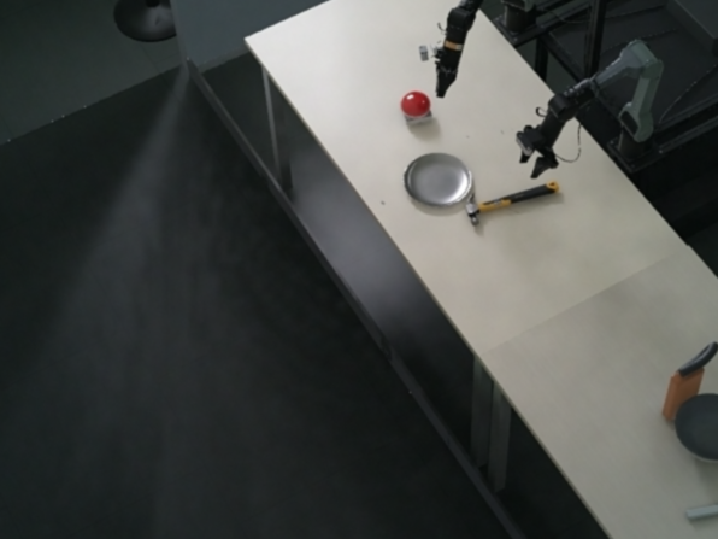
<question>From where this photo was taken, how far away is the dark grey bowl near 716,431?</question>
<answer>3.98 metres from the camera.</answer>
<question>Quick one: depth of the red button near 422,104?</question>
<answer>The camera is 4.58 metres from the red button near 422,104.</answer>
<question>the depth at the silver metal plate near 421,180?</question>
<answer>Its depth is about 4.49 metres.</answer>
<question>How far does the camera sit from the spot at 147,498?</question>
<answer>Its depth is about 4.78 metres.</answer>
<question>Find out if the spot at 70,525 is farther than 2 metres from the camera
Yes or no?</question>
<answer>Yes</answer>
